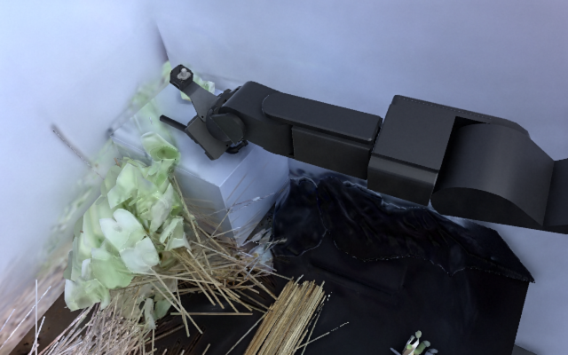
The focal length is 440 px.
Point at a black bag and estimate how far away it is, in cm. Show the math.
Position in the image: (299, 199)
Endpoints: (273, 214), (321, 218)
Size in the image = √((321 − 273)² + (218 − 214)²) = 48 px
True size ≈ 10.0 cm
Depth = focal length × true size ÷ size in the image = 440 × 10.0 ÷ 48 = 91.7 cm
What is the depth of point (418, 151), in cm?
49.5
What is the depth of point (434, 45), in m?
0.559
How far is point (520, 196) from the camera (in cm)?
46.1
